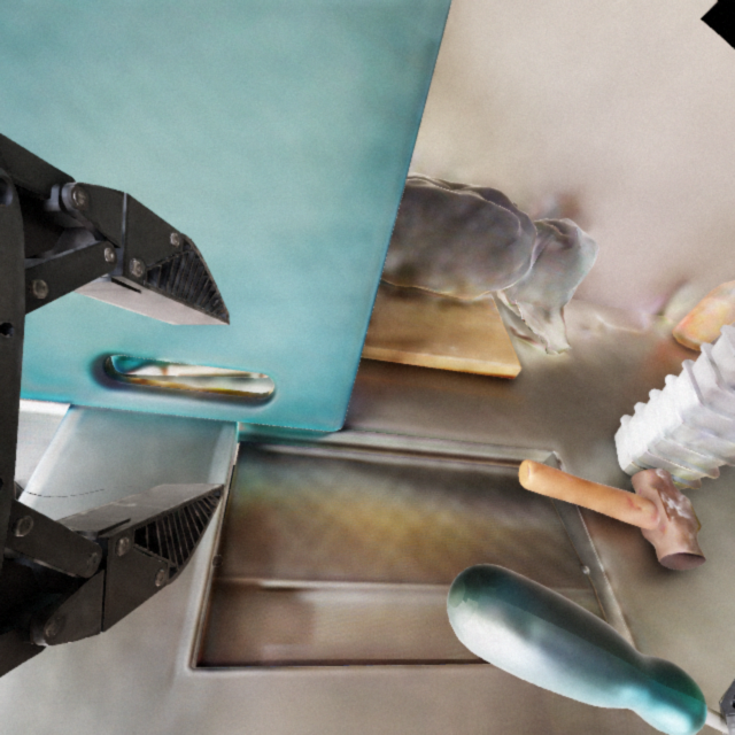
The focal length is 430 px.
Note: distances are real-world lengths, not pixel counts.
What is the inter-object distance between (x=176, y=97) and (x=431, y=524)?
33.9cm

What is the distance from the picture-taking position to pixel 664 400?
1.303ft

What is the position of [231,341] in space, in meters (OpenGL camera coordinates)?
(-0.098, 0.019, -0.309)

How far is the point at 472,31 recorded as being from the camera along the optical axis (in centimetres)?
40.5

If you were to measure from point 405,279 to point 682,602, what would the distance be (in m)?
0.379

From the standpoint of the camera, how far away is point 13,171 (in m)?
0.090

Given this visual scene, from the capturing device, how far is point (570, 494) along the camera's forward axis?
1.159 feet

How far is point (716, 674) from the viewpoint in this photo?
307 mm

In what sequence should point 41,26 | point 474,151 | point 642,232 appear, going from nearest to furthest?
point 41,26 < point 474,151 < point 642,232

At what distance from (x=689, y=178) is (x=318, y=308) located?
1.673ft

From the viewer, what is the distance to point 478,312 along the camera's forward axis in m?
0.517

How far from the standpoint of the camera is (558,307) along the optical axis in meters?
0.545

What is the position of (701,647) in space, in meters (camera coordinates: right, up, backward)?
(0.247, -0.207, -0.318)

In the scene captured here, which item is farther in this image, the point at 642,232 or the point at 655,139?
the point at 642,232

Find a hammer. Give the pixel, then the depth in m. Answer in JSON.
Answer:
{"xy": [671, 533], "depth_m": 0.349}

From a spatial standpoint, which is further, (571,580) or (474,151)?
(474,151)

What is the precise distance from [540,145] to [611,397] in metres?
0.299

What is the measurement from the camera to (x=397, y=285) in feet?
1.617
